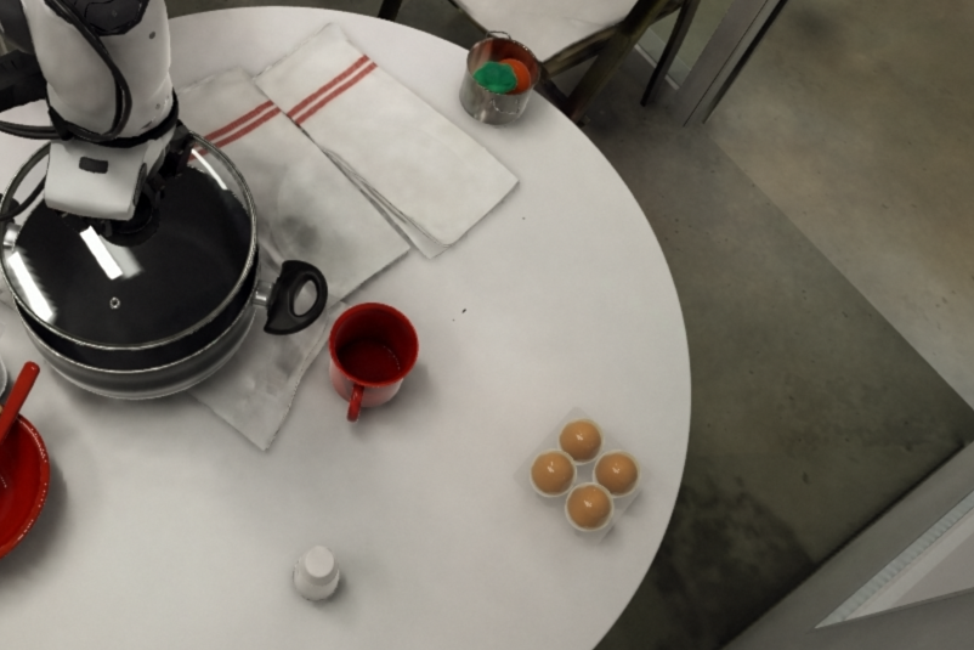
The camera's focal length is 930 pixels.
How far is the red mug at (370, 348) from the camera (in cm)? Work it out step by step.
True span ≈ 10.6 cm
Opposite edges: (353, 306), (390, 398)
Span in pixels = sqrt((390 - 353)^2 + (398 - 306)^2) = 99 px
Distance from the camera = focal length * true span / span in pixels = 930 * 10.6 / 99 = 99.6 cm
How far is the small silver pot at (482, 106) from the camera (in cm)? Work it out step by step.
True span ≈ 11.2 cm
Opposite edges: (476, 120), (516, 41)
Span in pixels = sqrt((516 - 476)^2 + (120 - 41)^2) = 89 px
Distance from the camera = focal length * true span / span in pixels = 930 * 11.2 / 89 = 117.0 cm
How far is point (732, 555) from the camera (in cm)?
165.9
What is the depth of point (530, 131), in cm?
120.1
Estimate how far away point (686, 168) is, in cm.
209.8
